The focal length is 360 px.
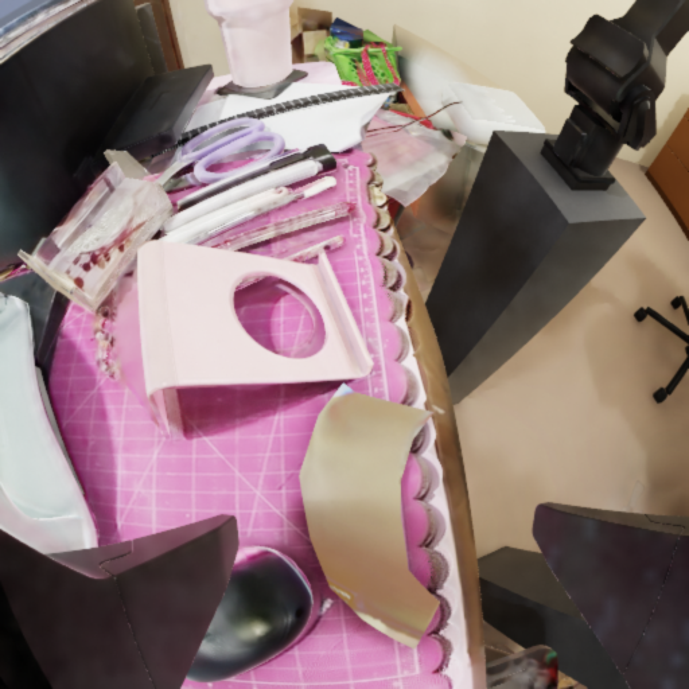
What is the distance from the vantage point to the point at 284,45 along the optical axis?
0.939 ft

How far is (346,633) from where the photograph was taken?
13.9 centimetres

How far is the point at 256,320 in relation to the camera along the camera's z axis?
0.687 feet

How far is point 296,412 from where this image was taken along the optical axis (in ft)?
0.61

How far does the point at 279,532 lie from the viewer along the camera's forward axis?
0.528 feet

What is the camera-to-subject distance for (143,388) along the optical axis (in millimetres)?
189

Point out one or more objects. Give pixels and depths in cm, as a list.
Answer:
- pink phone stand (199,324): 14.7 cm
- clear pen (294,225): 22.8 cm
- clear holder (115,205): 20.4 cm

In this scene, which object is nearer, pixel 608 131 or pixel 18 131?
pixel 18 131

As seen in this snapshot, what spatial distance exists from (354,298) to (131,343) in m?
0.15

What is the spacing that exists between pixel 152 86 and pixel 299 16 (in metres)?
1.17

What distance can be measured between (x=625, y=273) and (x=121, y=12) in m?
1.73

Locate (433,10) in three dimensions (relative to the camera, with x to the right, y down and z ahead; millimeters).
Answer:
(356, -1331, 955)

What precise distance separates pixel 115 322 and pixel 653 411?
147.5cm

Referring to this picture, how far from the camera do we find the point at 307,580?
14.6 centimetres

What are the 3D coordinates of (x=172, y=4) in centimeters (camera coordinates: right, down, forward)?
(-65.1, -129.0, 80.8)

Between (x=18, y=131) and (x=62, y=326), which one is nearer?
(x=18, y=131)

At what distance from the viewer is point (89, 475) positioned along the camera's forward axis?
0.17 m

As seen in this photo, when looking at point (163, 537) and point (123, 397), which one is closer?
point (163, 537)
